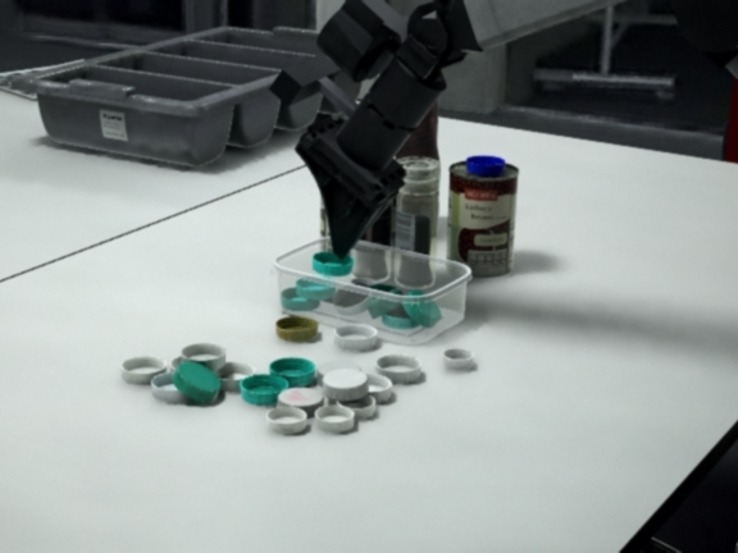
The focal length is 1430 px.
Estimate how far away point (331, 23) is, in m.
1.320
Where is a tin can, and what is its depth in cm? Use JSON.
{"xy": [488, 256], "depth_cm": 151.8}
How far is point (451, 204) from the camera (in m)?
1.523
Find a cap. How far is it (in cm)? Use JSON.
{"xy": [214, 360], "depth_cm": 124.2}
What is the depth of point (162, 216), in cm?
171.6
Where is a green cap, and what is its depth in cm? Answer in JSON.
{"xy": [342, 269], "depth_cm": 138.3}
